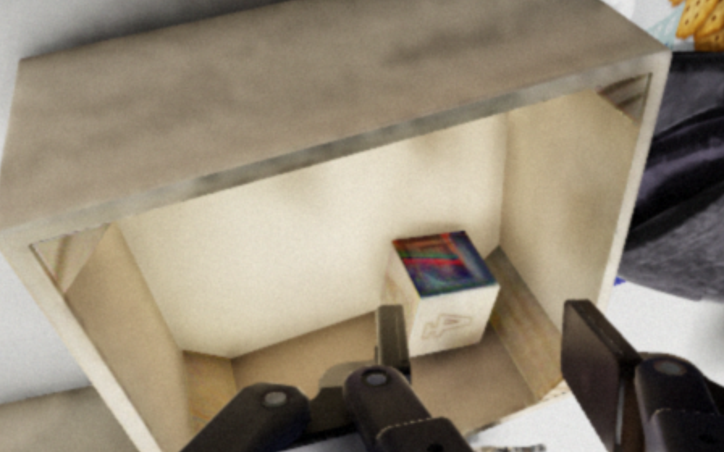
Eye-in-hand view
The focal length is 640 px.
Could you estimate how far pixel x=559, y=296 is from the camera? 203 millimeters
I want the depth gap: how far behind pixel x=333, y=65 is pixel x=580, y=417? 252 millimeters
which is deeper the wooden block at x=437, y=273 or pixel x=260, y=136 The wooden block at x=437, y=273
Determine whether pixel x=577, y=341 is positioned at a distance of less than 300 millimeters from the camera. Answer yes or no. Yes
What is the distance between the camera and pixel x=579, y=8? 141 millimeters
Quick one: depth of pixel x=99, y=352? 131 millimeters
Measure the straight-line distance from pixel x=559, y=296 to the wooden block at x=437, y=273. 40 millimeters
